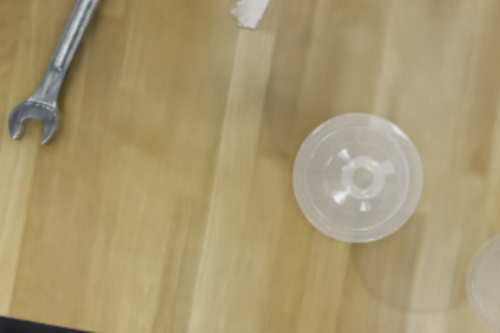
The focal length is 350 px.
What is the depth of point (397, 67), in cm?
26.3
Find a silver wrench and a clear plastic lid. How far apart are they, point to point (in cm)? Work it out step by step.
Silver wrench: at (52, 81), depth ≈ 25.7 cm
Clear plastic lid: at (347, 153), depth ≈ 24.1 cm
Offset in the image plane ≈ 21.9 cm
Depth offset = 25.7 − 24.1 = 1.6 cm
Total distance = √(offset in the image plane² + depth offset²) = √(21.9² + 1.6²) = 22.0 cm
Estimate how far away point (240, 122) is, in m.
0.264
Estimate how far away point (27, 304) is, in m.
0.265
